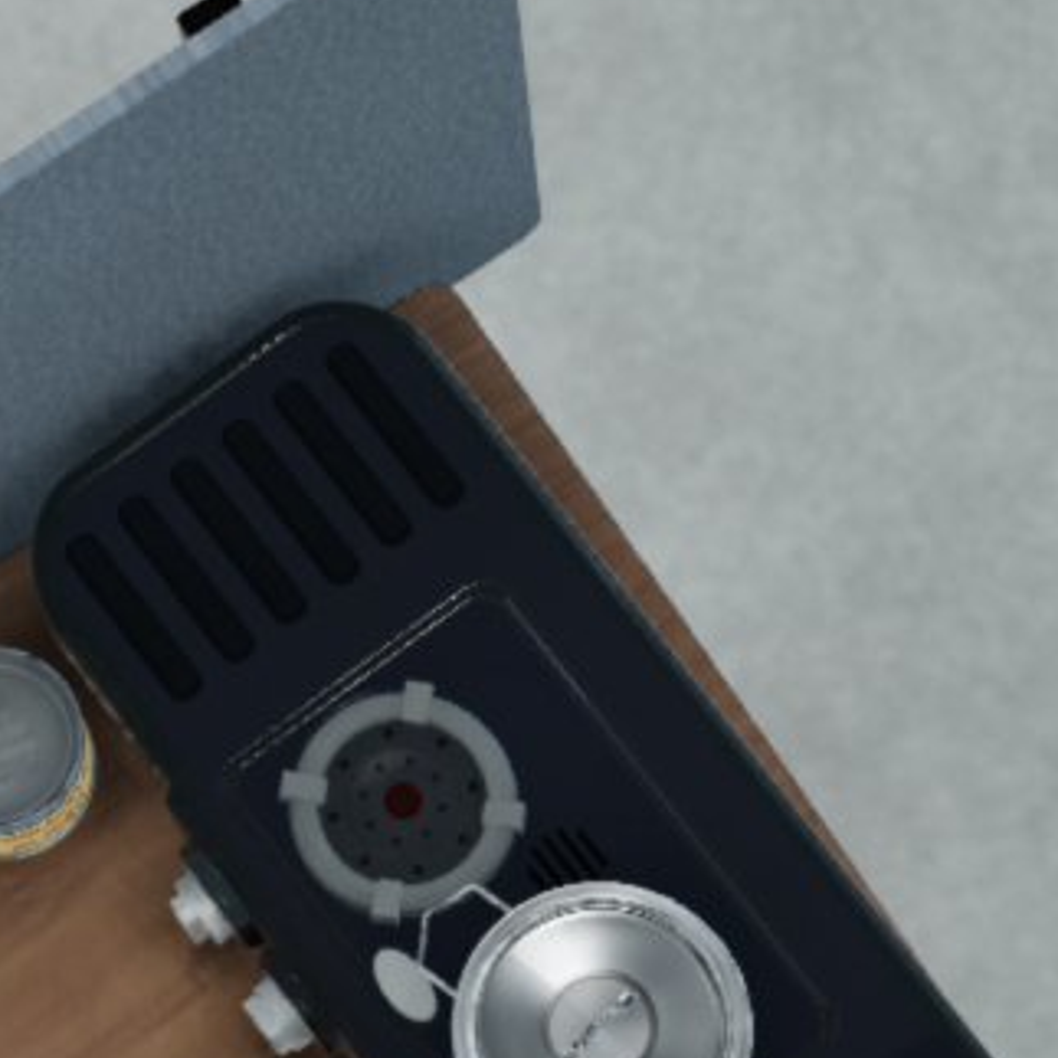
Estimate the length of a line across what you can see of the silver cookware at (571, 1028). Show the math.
Real span ≈ 10.1 cm
Edges: (452, 1028), (750, 1028)
Span in the image = 750 − 452 = 298 px
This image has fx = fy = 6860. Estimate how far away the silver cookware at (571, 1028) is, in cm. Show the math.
Distance from the camera = focal length × real span / span in the image = 6860 × 10.1 / 298 = 232.5 cm
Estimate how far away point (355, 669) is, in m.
2.420
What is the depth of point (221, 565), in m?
2.435
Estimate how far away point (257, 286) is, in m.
2.459
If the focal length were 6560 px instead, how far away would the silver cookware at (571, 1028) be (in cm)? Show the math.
Distance from the camera = focal length × real span / span in the image = 6560 × 10.1 / 298 = 222.3 cm
